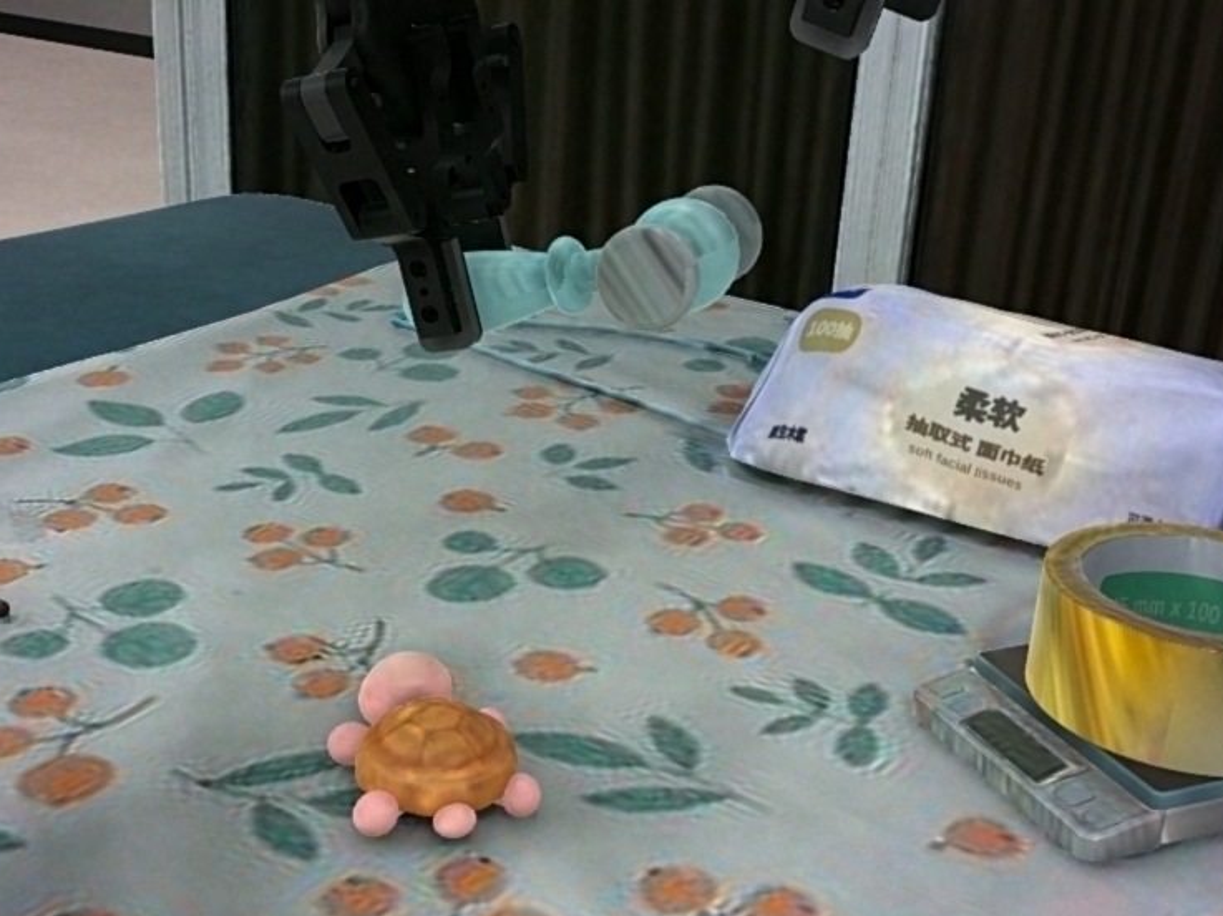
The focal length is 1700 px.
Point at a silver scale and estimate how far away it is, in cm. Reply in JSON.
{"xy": [1037, 760], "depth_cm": 53.9}
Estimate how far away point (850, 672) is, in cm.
61.4
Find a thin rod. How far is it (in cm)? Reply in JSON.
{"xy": [672, 414], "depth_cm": 84.9}
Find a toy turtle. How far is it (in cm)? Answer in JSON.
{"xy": [417, 752], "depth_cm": 50.8}
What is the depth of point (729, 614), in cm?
65.3
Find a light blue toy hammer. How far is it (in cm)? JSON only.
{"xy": [707, 244], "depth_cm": 54.9}
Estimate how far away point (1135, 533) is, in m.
0.584
